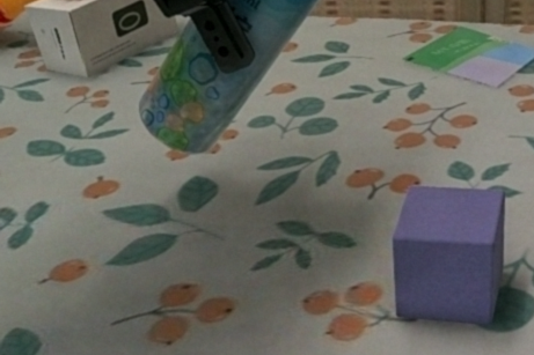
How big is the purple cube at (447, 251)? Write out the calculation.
Actual size ≈ 7.2 cm
Edge pixels: (444, 321), (451, 187)
Size in pixels = √((451 - 444)² + (321 - 187)²) = 134 px
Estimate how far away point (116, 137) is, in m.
0.647
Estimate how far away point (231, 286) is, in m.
0.472
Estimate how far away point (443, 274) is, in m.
0.415
